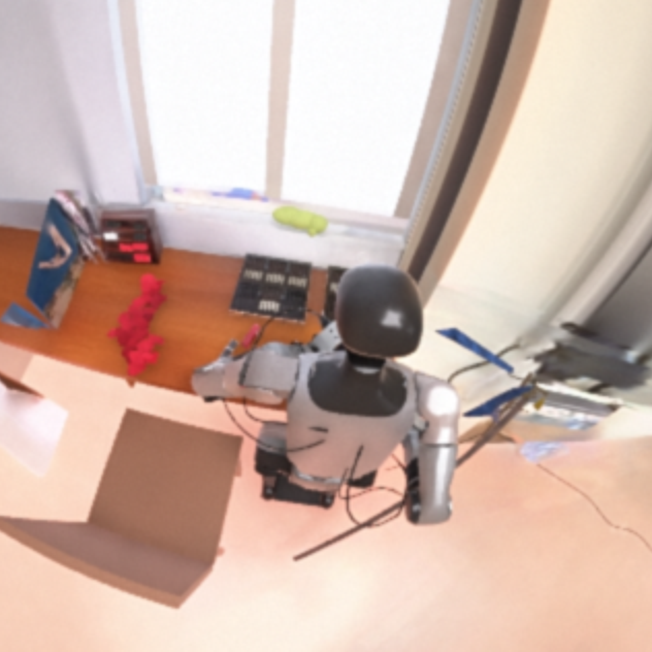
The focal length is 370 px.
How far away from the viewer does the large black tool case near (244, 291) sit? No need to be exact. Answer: About 110 cm.
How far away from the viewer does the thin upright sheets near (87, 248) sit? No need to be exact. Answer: About 106 cm.
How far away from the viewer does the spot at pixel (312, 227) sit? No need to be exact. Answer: About 109 cm.
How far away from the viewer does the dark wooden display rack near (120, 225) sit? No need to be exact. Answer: About 101 cm.
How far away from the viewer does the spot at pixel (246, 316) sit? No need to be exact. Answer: About 106 cm.
